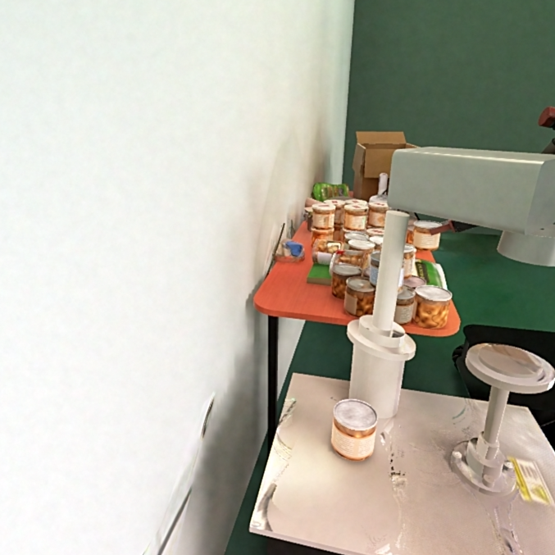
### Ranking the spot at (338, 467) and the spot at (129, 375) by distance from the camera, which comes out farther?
spot at (338, 467)

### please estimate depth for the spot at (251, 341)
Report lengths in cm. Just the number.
122.2

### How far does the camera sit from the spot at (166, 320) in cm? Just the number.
65.7

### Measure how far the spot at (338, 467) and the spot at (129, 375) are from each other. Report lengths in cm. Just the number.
43.2

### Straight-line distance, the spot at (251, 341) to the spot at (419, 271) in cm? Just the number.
57.4

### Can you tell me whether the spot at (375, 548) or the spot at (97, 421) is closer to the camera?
spot at (97, 421)

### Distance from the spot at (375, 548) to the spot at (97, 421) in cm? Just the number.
45.4

